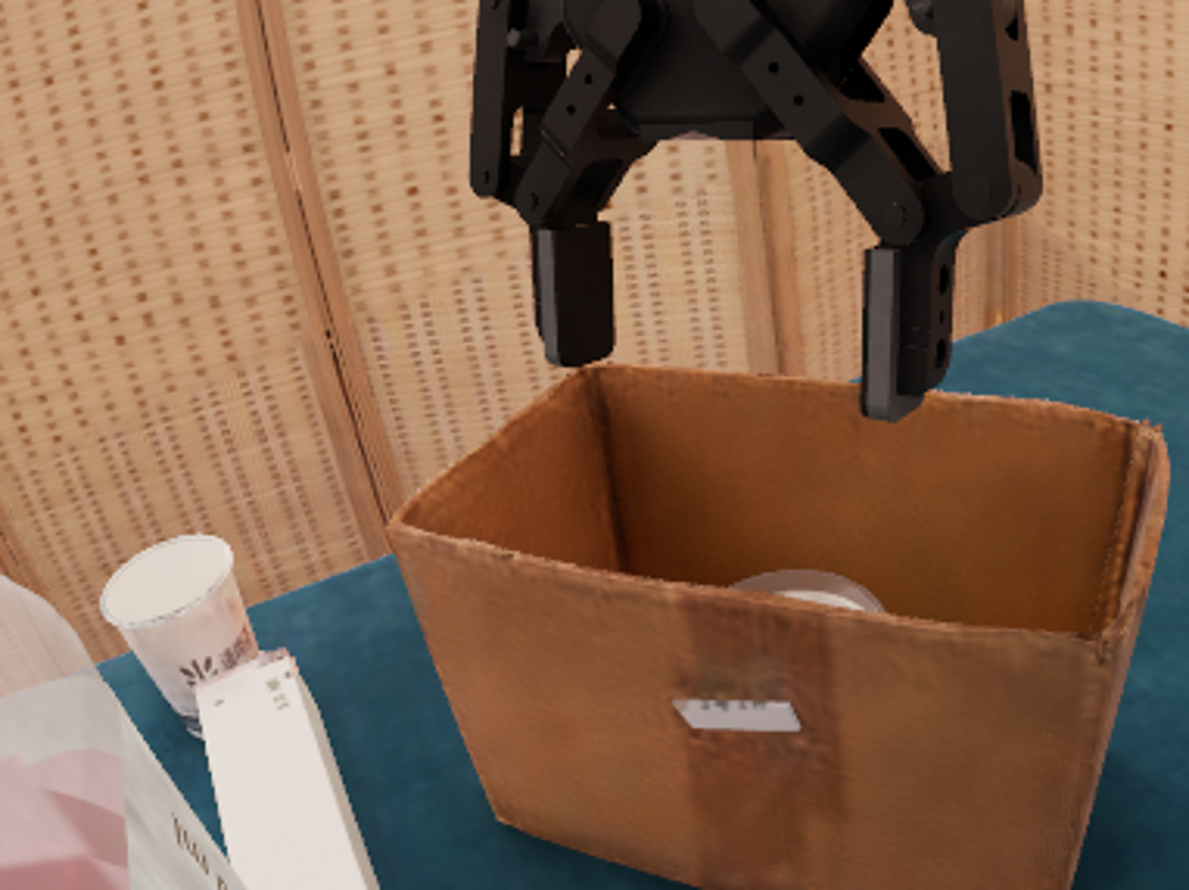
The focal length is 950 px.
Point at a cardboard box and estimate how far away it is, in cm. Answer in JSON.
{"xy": [792, 757], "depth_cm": 27.3}
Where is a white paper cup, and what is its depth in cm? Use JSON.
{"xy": [166, 630], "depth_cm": 37.7}
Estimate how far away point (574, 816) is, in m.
0.339
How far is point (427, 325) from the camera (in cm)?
105.2
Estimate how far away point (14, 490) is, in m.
0.934
